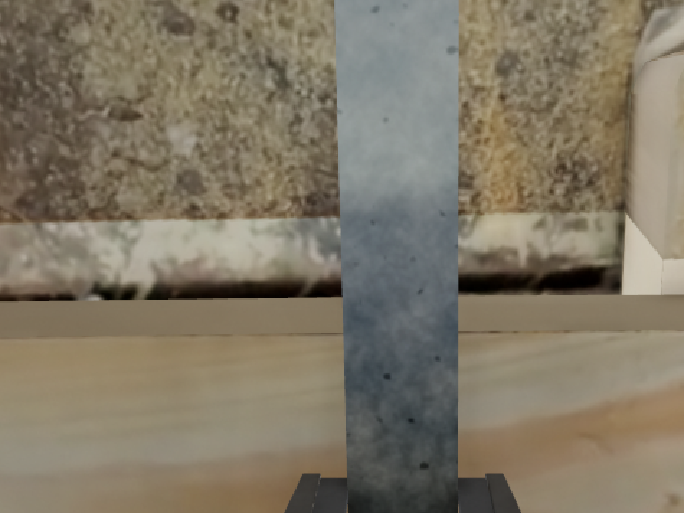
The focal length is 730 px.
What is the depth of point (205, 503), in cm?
24.0
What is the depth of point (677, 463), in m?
0.24
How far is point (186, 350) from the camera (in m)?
0.23
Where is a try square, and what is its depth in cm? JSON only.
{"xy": [409, 152], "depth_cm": 16.7}
